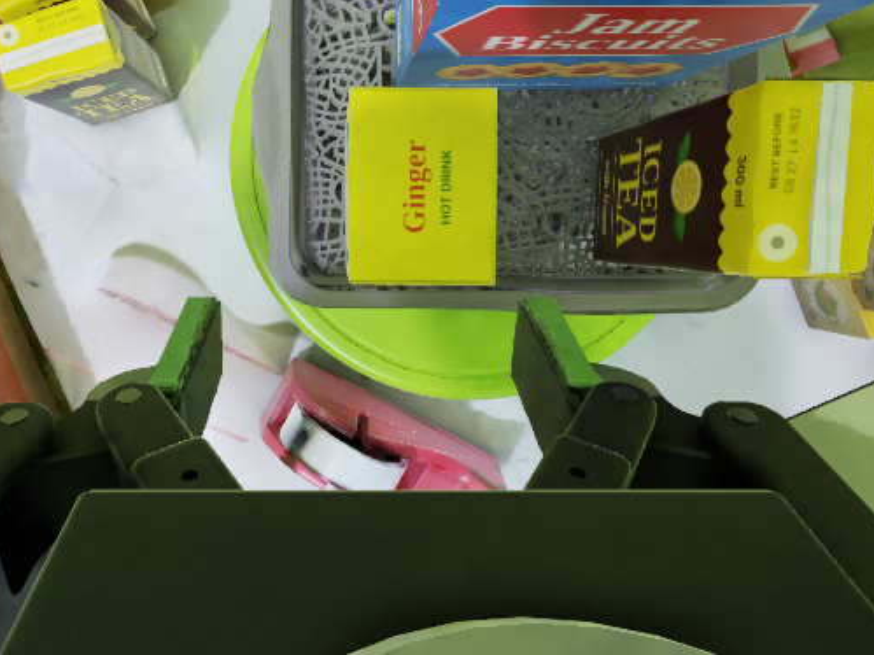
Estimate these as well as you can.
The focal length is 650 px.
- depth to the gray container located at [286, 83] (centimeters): 31.2
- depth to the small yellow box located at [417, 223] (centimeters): 21.7
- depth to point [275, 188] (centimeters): 31.6
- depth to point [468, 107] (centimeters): 21.5
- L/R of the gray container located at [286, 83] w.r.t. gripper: left
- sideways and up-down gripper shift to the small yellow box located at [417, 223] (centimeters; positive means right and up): (1.8, 0.7)
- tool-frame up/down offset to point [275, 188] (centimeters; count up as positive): -1.3
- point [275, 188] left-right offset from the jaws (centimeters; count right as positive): -4.0
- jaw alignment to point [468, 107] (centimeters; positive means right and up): (3.5, 4.2)
